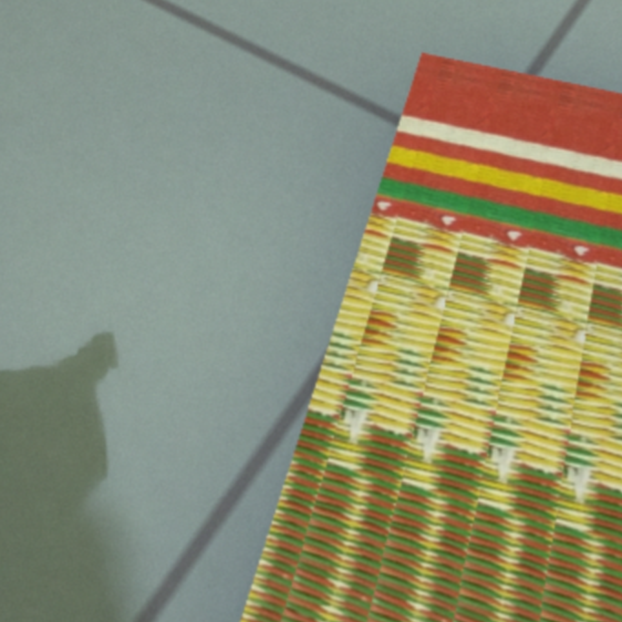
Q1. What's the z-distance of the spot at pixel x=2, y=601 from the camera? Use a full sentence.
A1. The spot at pixel x=2, y=601 lies at roughly 46.1 cm from the camera.

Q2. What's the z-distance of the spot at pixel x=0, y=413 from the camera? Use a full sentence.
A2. The spot at pixel x=0, y=413 lies at roughly 50.3 cm from the camera.

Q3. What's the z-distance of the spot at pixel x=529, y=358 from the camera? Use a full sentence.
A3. The spot at pixel x=529, y=358 lies at roughly 50.0 cm from the camera.

